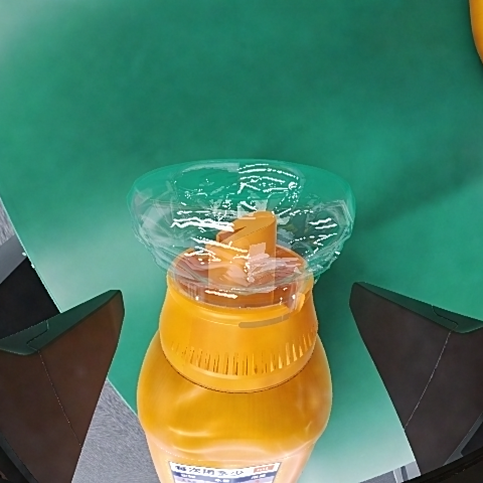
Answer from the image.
camera to the spot at pixel 331,147 distance pls
(Unit: meters) Answer: Around 0.111 m.
Distance from the jaw tips to the spot at pixel 63,226 along the approach axis? (Unit: meters) Answer: It's 0.026 m.
Relative to my gripper, is the spot at pixel 63,226 on the left or the right? Answer: Left, that's it.
Which ways, and how much each, should the gripper shift so its fingertips land on the spot at pixel 356,116? (Unit: meters) Answer: Estimate: 0.048 m to the right, 0.070 m up and 0.021 m forward.
Relative to my gripper, is the spot at pixel 331,147 on the left or the right? Answer: Right for the spot at pixel 331,147.
